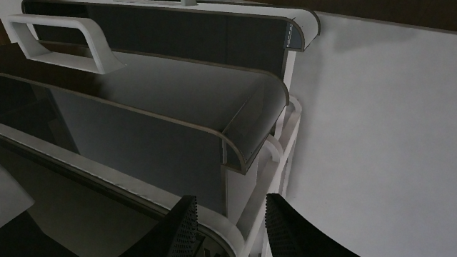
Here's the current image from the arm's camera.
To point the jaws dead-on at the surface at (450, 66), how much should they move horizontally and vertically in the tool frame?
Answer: 19.3cm to the right / 6.5cm up
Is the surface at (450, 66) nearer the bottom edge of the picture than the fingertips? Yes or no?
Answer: No
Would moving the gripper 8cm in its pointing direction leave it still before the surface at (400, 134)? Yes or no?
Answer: Yes
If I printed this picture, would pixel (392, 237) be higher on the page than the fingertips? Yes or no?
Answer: No
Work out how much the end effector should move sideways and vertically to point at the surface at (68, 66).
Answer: 12.1cm to the left / 6.4cm up
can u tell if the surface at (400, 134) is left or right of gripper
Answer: Right
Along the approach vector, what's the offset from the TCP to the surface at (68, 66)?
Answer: 9.0cm
